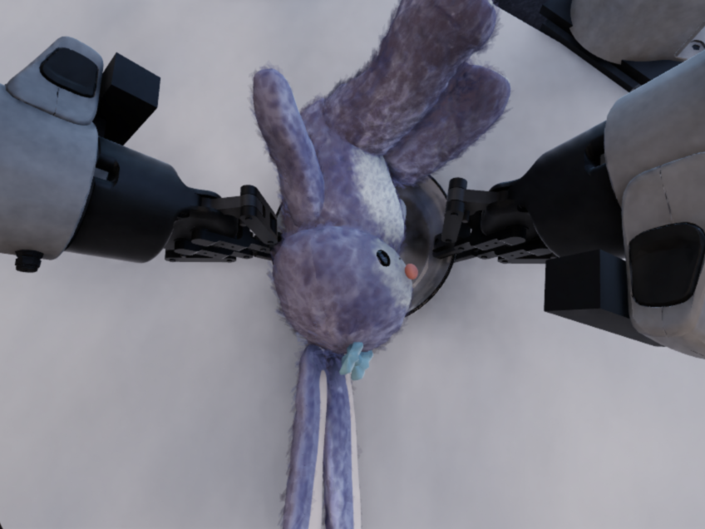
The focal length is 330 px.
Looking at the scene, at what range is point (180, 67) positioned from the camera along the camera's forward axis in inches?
18.62

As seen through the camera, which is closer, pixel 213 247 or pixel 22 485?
pixel 213 247

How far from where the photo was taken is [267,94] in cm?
20.3

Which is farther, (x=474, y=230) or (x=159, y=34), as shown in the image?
(x=159, y=34)

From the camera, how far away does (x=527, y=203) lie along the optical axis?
0.609 feet

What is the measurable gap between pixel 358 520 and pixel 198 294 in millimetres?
267

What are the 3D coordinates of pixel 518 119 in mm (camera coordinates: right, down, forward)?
(199, -173, 381)

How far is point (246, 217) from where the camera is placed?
0.787 ft

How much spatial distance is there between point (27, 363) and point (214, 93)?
38.2cm

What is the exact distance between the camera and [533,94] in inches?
15.29

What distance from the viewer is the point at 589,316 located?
14.0cm

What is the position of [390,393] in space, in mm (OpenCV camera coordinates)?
(38, 124, 316)

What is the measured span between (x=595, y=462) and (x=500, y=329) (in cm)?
13.4

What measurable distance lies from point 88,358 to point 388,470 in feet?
1.092

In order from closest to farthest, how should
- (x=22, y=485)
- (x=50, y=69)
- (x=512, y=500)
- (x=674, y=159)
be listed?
1. (x=674, y=159)
2. (x=50, y=69)
3. (x=512, y=500)
4. (x=22, y=485)

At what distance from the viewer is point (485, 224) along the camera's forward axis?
0.225 m

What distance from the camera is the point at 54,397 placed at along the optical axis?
0.360m
